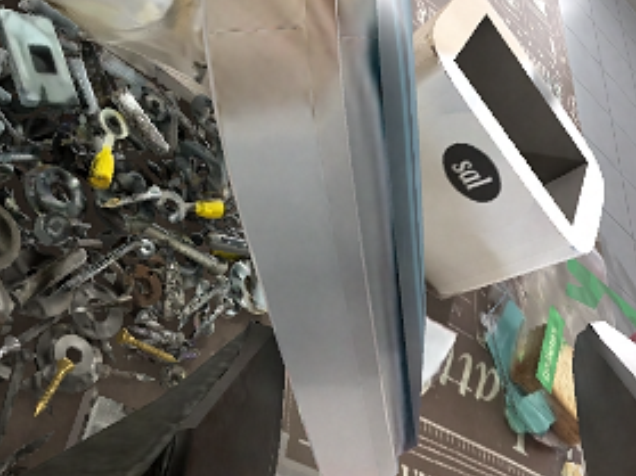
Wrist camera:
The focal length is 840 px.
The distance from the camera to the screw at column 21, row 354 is 28.6 cm.
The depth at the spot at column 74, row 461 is 9.0 cm.
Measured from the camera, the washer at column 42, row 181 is 30.6 cm away.
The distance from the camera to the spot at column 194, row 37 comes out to 35.3 cm.
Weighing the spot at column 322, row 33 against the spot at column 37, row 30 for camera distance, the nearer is the spot at column 322, row 33.
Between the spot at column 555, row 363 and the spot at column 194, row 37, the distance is 29.4 cm.
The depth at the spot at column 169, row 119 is 36.7 cm.
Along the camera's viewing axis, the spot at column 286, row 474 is 34.0 cm out.
